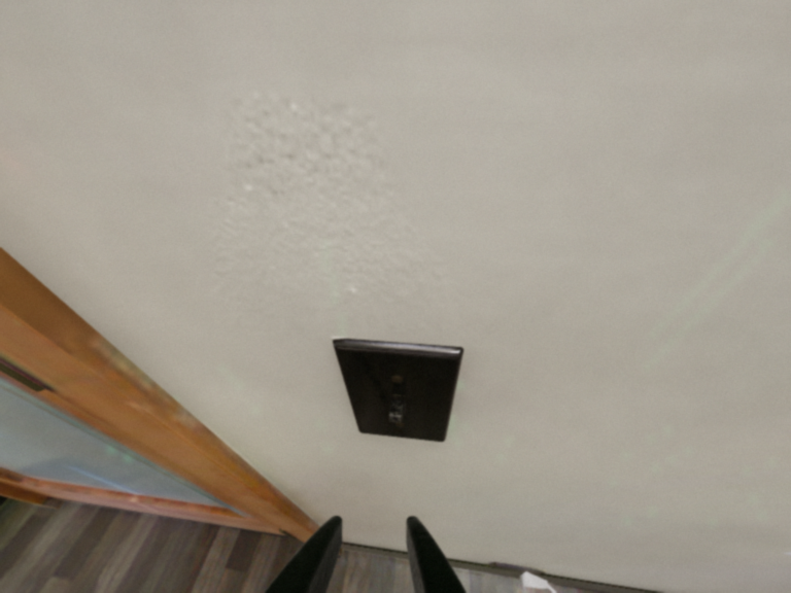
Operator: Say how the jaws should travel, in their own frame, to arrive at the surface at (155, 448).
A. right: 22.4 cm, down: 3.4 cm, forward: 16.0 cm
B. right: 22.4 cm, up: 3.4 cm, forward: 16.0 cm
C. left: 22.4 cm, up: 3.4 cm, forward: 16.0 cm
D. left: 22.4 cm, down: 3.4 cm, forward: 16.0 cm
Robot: D.
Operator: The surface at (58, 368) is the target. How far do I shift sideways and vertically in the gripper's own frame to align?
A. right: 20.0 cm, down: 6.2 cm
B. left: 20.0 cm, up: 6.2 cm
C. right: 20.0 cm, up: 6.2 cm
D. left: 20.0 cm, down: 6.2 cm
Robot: B.
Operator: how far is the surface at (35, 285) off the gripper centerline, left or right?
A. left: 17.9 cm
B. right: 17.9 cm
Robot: A.
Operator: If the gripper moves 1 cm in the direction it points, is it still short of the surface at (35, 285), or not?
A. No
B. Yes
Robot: B.
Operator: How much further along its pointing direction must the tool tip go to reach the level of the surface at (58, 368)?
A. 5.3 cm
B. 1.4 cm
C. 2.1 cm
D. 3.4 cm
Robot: A.
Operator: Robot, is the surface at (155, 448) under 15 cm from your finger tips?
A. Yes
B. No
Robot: B.
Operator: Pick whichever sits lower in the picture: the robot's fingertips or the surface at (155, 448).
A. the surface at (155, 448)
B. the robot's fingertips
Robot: B.
